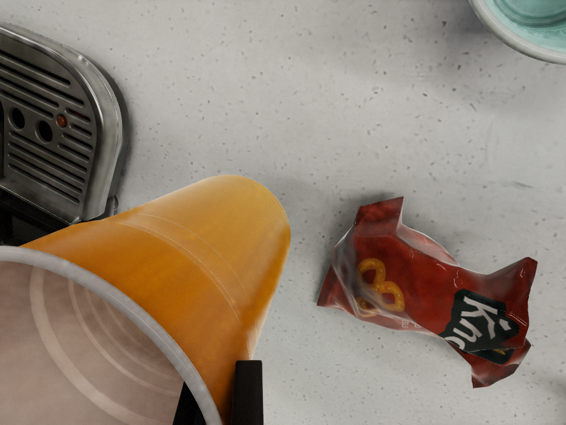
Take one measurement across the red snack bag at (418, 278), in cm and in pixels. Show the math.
Real size ≈ 12.2 cm
Opposite edges: (342, 238), (525, 335)
Apparent size = √((525 - 342)² + (335 - 238)²) = 207 px
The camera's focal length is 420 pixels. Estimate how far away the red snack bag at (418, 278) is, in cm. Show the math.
Distance = focal length × real size / apparent size = 420 × 12.2 / 207 = 24.8 cm
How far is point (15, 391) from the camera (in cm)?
13.8
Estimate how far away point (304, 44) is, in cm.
29.6
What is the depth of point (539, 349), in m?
0.303
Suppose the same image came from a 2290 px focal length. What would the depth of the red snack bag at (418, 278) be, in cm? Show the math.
Distance = focal length × real size / apparent size = 2290 × 12.2 / 207 = 135.0 cm
